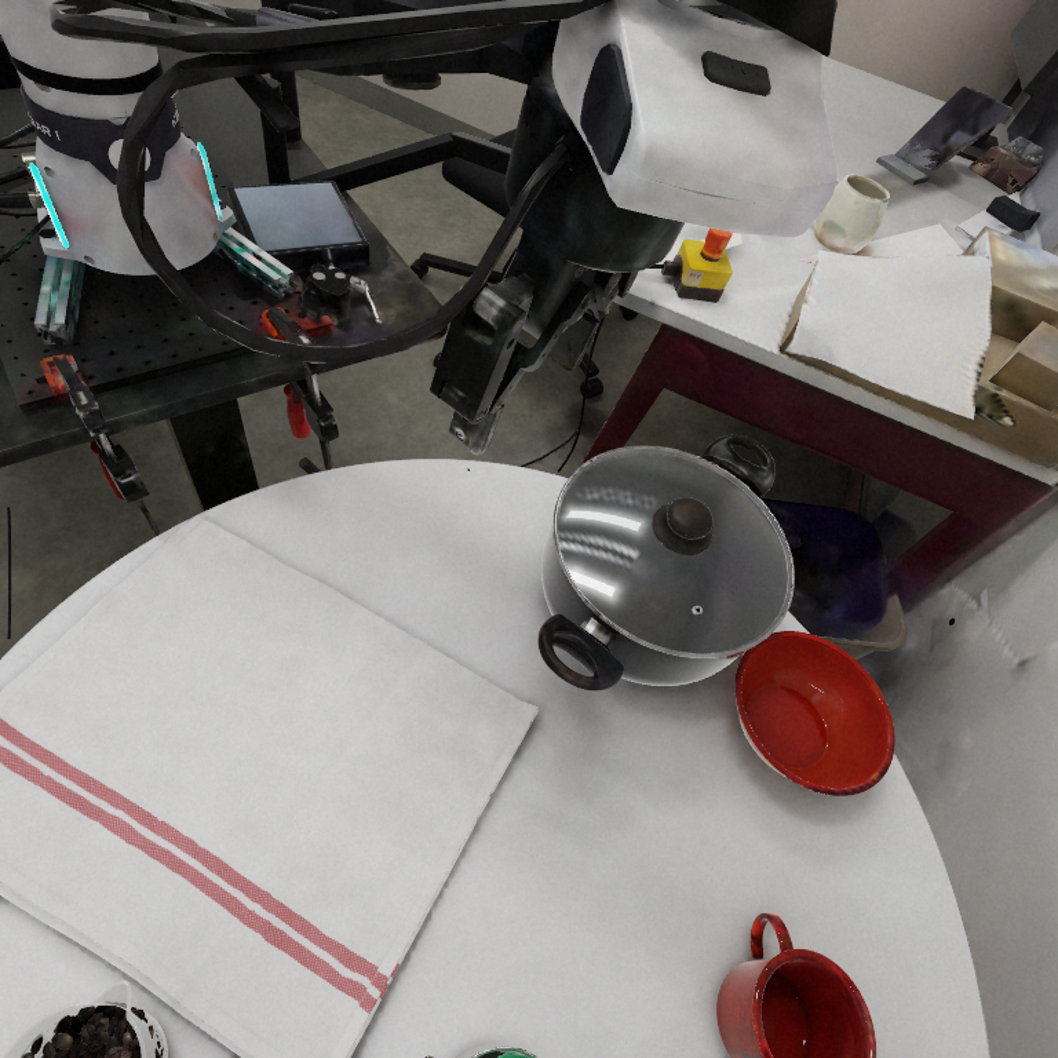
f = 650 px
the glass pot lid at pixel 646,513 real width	244 millimeters
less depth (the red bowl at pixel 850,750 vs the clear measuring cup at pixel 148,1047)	the clear measuring cup
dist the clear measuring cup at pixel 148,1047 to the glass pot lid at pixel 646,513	534 millimeters
